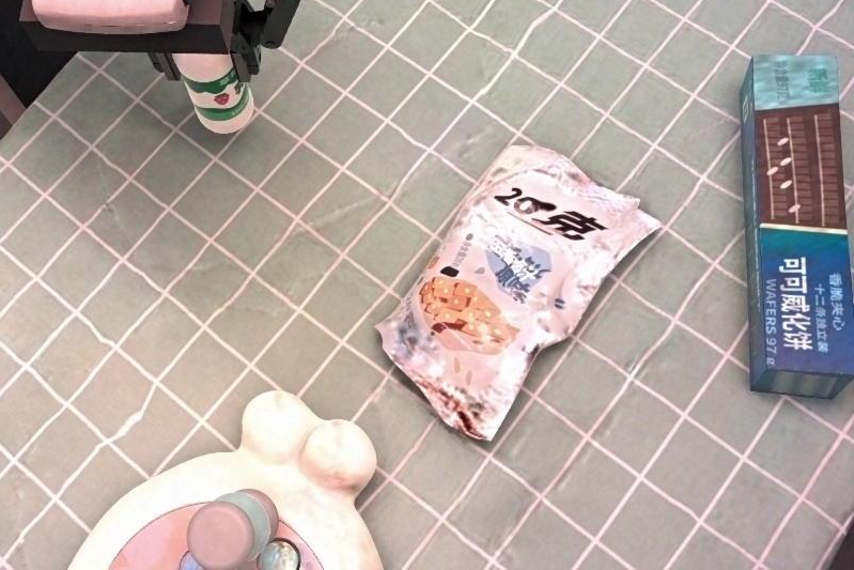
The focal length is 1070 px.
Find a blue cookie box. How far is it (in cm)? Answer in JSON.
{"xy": [792, 213], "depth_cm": 63.7}
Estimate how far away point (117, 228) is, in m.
0.731
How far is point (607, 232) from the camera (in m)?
0.672
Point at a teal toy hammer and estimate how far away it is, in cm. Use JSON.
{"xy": [223, 538], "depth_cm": 52.7}
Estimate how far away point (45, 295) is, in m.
0.718
